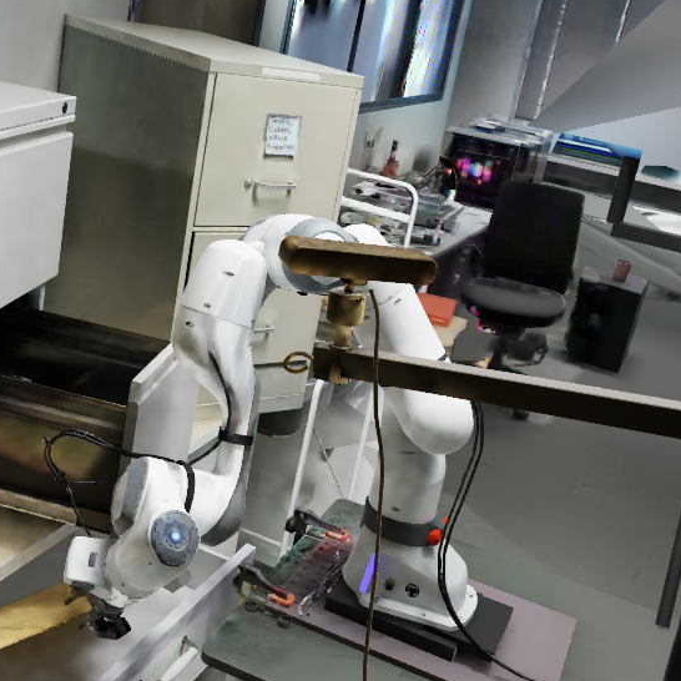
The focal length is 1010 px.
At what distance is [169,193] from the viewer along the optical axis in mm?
2043

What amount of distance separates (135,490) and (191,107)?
2.920ft

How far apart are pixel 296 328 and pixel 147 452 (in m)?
0.710

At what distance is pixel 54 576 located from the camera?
1813 millimetres

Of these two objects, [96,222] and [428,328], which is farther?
[96,222]

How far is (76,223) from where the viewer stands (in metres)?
2.400

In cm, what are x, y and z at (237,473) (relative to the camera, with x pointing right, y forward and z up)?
(-14.5, 142.5, -18.6)

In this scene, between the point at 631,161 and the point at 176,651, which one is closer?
the point at 176,651

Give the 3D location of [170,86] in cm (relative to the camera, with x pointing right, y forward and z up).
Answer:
(-34.3, 201.4, 51.2)

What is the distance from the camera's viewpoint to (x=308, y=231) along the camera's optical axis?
135.3 centimetres

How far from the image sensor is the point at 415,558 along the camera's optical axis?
161.5cm

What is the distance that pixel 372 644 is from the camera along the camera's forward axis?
159.3 centimetres

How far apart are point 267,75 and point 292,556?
0.923 m

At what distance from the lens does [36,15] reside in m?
2.297

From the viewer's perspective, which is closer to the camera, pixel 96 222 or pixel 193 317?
pixel 193 317

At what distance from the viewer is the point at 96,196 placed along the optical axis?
2.306 meters

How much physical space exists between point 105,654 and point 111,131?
1.143m
